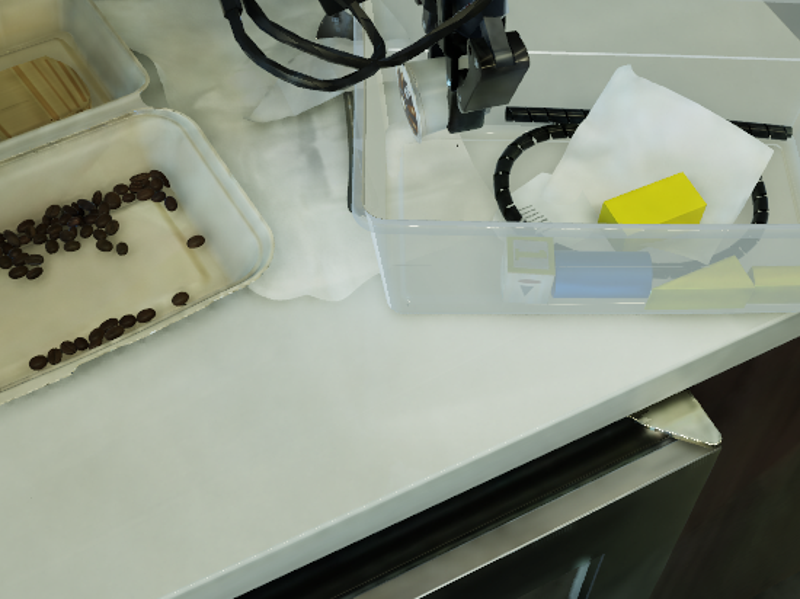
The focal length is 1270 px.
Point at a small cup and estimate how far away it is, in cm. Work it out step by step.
Pixel: (429, 102)
Opposite edges: (419, 59), (430, 133)
Apparent span = sqrt((430 - 419)^2 + (133 - 59)^2) = 75 px
Actual span: about 4.2 cm
Depth = focal length * actual span / apparent span = 1270 * 4.2 / 75 = 71.1 cm
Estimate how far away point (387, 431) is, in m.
0.73
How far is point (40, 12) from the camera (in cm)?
87.0
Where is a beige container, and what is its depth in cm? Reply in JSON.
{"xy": [159, 258], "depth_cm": 78.2}
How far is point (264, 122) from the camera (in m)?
0.86
